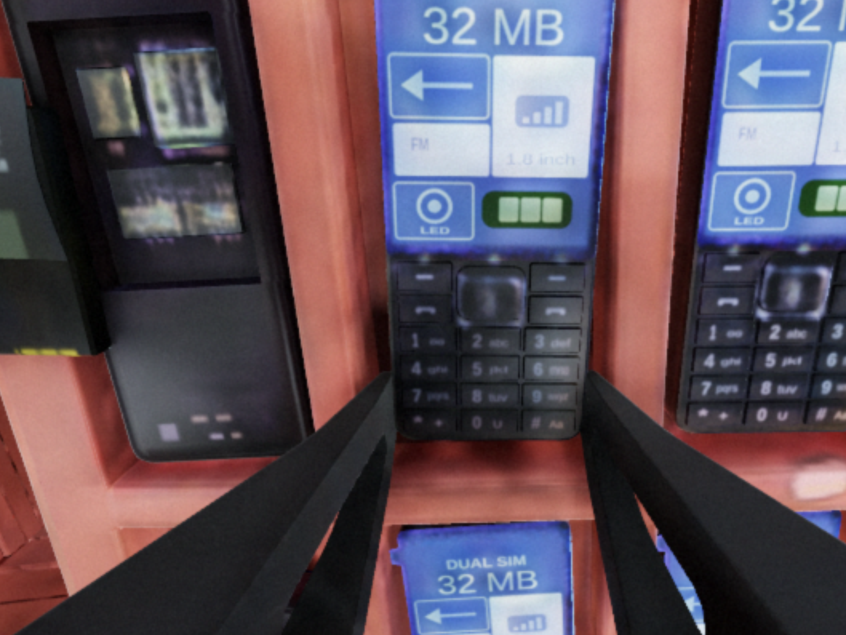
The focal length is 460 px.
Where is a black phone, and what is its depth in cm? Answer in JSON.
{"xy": [530, 143], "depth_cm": 9.5}
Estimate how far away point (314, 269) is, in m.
0.100
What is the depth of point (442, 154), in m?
0.095
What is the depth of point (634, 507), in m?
0.095
